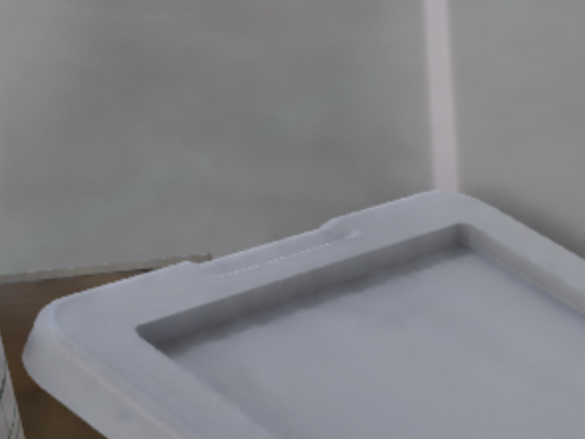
distance camera to pixel (149, 161)	66.7 centimeters
pixel (562, 206) or pixel (244, 287) farther away	pixel (562, 206)
pixel (441, 151) depth estimate	65.0 centimeters
depth reading for pixel (18, 198)	66.4 centimeters
pixel (582, 34) camera range	67.6 centimeters
pixel (394, 145) depth estimate	65.5 centimeters
range pixel (149, 161) to pixel (244, 287)	16.4 centimeters
